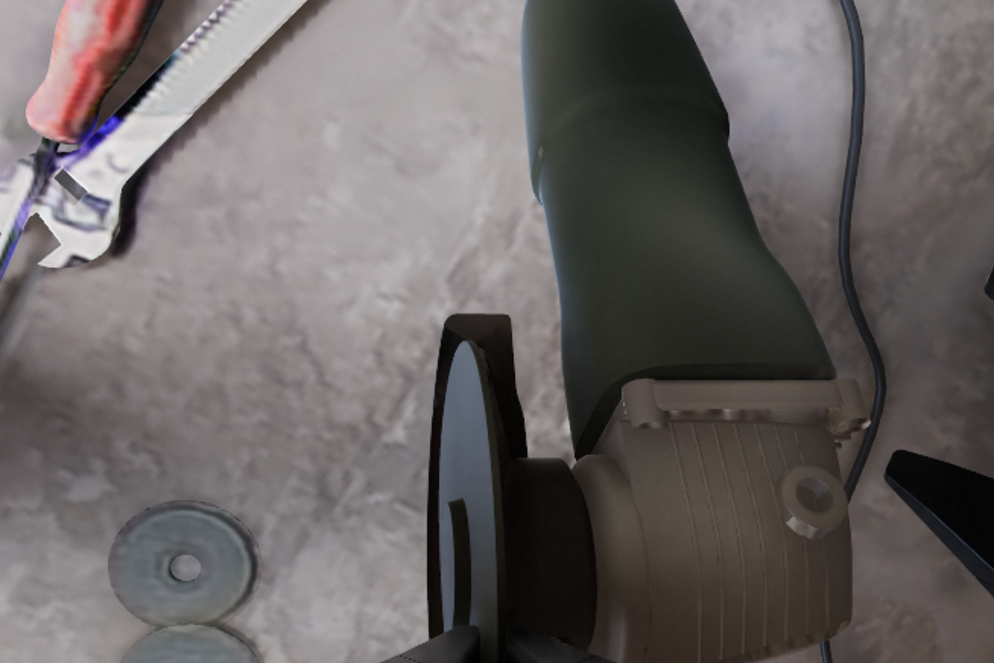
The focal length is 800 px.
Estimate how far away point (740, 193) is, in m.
0.232
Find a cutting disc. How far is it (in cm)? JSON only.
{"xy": [213, 546], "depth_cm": 42.8}
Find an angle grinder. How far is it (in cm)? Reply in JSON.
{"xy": [616, 116], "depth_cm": 24.0}
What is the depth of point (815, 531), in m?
0.170
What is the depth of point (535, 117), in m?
0.266
